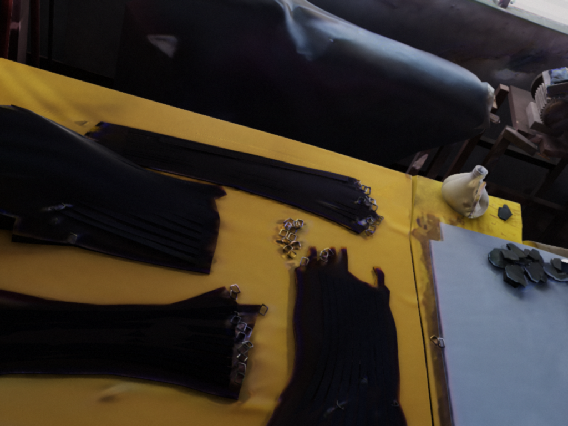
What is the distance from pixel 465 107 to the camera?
9.639 feet

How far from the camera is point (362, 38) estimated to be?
295.5 centimetres

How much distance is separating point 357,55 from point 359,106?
19.4 cm

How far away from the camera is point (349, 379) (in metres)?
1.811

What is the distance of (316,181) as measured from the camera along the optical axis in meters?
2.254

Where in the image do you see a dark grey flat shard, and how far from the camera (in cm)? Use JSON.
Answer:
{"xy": [534, 276], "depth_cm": 224.0}

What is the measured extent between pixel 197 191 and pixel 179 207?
95 mm

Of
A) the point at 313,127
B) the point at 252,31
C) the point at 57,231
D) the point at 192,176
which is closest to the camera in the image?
the point at 57,231

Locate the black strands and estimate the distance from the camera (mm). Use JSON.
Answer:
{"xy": [329, 195], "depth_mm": 2228}

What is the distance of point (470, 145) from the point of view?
331.5cm

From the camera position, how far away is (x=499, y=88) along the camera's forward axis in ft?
10.242

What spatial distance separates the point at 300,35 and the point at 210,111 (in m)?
0.446

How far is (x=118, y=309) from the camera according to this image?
1759 mm

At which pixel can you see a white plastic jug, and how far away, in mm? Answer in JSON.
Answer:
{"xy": [464, 201], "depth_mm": 2343}

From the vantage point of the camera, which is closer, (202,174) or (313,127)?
(202,174)

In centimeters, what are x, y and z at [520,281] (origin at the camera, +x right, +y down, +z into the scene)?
(69.5, 20.2, 220.3)

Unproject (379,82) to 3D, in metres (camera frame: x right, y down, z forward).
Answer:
(0.365, -0.500, 2.874)

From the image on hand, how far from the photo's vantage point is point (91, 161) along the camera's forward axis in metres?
1.964

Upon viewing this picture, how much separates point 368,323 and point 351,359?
0.435 feet
